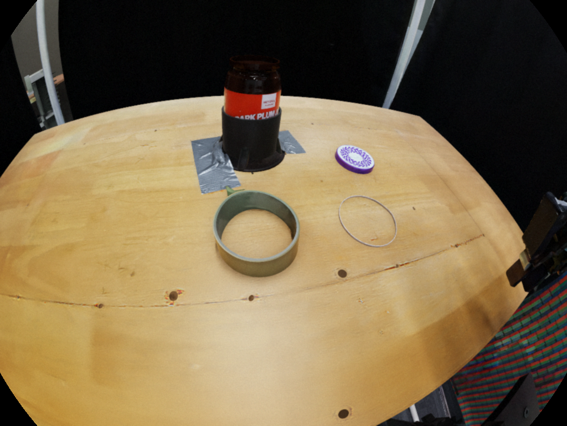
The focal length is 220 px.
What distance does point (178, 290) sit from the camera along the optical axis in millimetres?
174

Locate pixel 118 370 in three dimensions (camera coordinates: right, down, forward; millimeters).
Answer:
(-135, 128, 115)

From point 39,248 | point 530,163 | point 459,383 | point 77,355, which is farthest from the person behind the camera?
point 459,383

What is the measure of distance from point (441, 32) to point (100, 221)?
1012mm

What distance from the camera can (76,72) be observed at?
40.3 centimetres

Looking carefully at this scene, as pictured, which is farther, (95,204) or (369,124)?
(369,124)

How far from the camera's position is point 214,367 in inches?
5.45

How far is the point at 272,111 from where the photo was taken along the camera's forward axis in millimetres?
251

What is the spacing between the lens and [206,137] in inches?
13.01

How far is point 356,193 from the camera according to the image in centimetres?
28.9

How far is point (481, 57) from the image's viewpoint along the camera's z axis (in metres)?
0.35

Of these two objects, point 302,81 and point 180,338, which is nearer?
point 180,338

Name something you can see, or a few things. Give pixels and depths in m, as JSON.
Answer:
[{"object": "black holder", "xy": [231, 152], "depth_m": 0.284}, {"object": "dark brown container", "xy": [255, 96], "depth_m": 0.225}]

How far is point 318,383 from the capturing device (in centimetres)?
14.0

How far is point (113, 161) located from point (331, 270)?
343mm

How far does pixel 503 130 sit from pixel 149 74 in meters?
1.08

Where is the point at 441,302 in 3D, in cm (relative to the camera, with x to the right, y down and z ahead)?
(17.8, 10.0, 19.6)

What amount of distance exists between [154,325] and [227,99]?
0.25 meters
